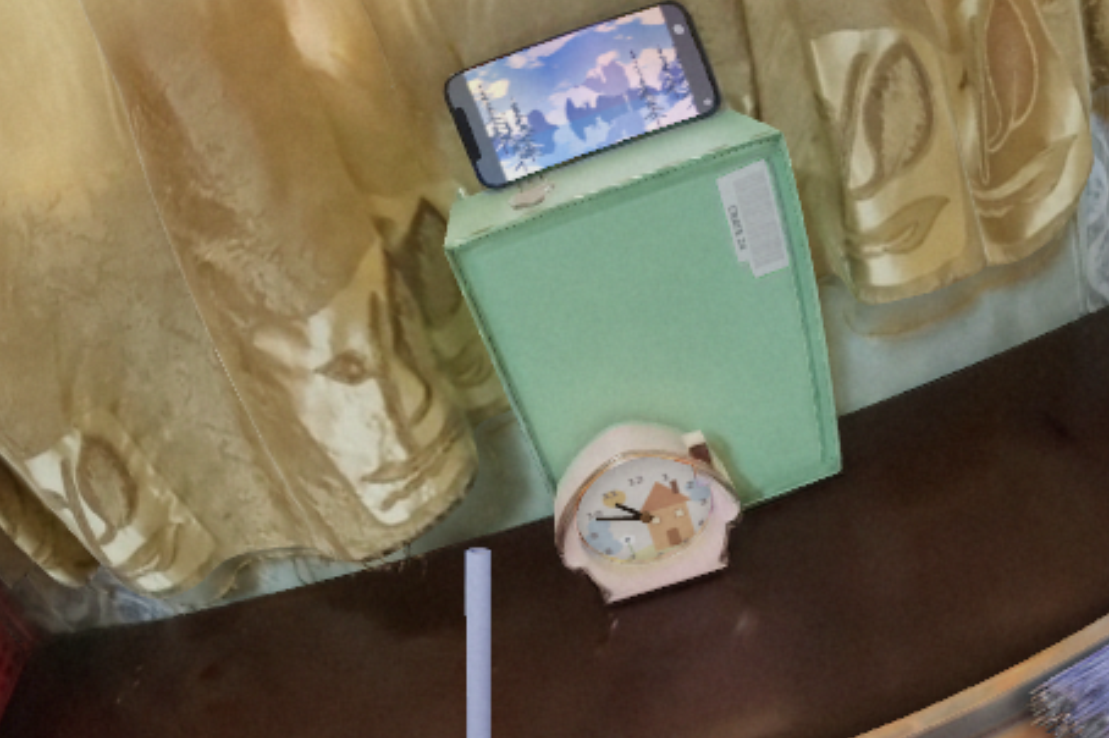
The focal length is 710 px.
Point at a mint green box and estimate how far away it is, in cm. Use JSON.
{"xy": [719, 277], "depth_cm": 39.4}
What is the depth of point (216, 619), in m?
0.582
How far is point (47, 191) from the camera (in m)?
0.396
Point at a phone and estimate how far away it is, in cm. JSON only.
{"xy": [616, 96], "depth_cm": 41.3}
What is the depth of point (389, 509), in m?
0.466
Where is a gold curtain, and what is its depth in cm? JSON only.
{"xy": [179, 358], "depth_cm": 49.0}
